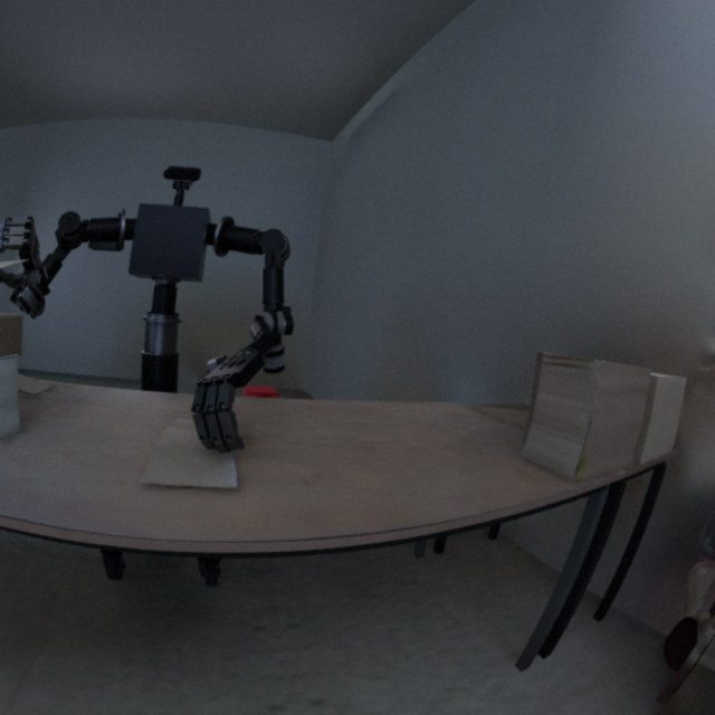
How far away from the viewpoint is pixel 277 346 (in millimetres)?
981

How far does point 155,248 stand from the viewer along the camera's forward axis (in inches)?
45.82

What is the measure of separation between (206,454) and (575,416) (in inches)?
32.72

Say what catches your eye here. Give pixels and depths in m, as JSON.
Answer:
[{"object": "cardboard sheet", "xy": [186, 457], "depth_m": 0.646}]

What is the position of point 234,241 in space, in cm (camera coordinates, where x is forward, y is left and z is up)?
(126.9, 47.3, 44.3)

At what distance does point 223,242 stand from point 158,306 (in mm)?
356

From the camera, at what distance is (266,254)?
4.091 feet

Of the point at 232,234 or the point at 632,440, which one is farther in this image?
the point at 232,234

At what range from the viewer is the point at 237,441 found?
0.674 metres

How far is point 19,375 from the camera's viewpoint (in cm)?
89.7

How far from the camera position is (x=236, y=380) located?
71.6 centimetres

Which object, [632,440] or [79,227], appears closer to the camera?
[632,440]

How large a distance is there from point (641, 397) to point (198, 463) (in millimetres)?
1112

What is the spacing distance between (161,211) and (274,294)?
572 millimetres

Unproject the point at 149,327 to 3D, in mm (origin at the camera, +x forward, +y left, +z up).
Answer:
(1217, 802, 114)

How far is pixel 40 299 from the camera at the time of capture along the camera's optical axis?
0.804 metres

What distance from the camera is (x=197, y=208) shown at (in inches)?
47.16

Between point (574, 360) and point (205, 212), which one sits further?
point (205, 212)
